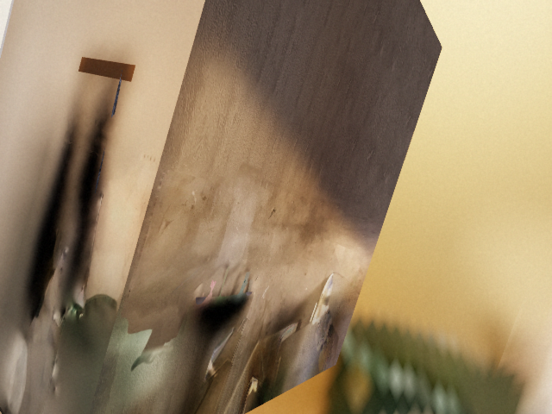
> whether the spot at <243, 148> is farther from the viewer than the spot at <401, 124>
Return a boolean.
false
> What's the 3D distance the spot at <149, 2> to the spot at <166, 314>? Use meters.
1.27
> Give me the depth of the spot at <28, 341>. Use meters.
1.82
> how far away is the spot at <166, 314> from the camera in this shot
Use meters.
1.64
